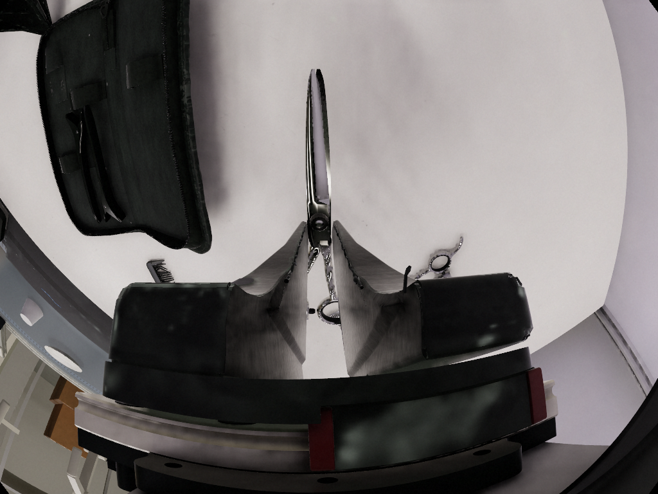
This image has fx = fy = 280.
distance from the hair clip at (106,191) to the white plate at (58,357) is roughly 57.3 centimetres
Between the black comb at (155,273) and the hair clip at (106,191), the more distant from the lens is the black comb.
As far as I can tell, the white cup at (35,312) is 29.2 centimetres from the camera.
